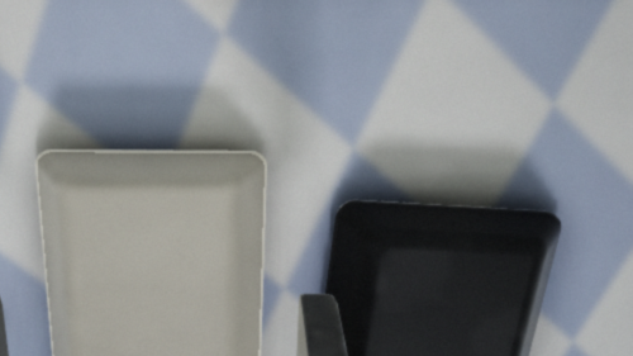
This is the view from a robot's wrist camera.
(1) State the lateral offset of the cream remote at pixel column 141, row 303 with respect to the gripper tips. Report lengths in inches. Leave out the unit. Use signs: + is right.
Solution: -0.1
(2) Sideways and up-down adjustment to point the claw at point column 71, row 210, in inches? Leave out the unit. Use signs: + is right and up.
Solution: -0.6, 0.8
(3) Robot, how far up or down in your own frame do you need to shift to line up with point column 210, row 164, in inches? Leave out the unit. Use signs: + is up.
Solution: 1.1
